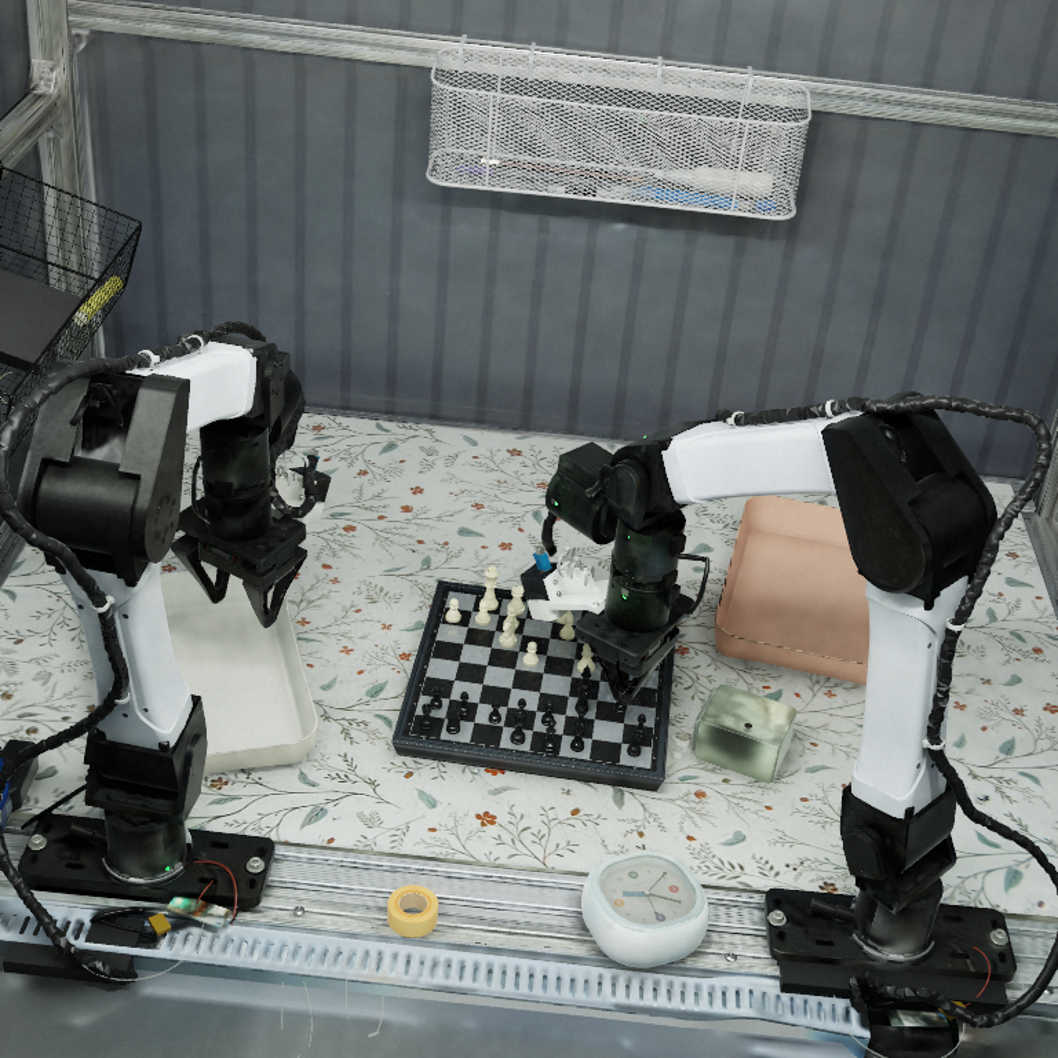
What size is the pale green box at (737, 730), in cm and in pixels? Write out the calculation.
True span ≈ 9.3 cm
Opposite edges: (697, 717), (789, 748)
Apparent span = √((789 - 697)² + (748 - 717)²) = 97 px
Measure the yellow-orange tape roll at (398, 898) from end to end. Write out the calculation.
True span ≈ 4.3 cm
Opposite edges: (412, 886), (412, 938)
Apparent span = 938 - 886 = 52 px
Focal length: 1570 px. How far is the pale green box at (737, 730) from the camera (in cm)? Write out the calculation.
Depth = focal length × true span / apparent span = 1570 × 9.3 / 97 = 150.5 cm
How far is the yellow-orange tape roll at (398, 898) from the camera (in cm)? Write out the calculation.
Depth = focal length × true span / apparent span = 1570 × 4.3 / 52 = 129.8 cm
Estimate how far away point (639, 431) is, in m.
1.958
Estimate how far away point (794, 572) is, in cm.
171.9
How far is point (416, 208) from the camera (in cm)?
181.6
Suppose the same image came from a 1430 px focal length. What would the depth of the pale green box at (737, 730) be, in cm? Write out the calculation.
Depth = focal length × true span / apparent span = 1430 × 9.3 / 97 = 137.1 cm
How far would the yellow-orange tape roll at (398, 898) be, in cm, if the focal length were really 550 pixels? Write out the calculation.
Depth = focal length × true span / apparent span = 550 × 4.3 / 52 = 45.5 cm
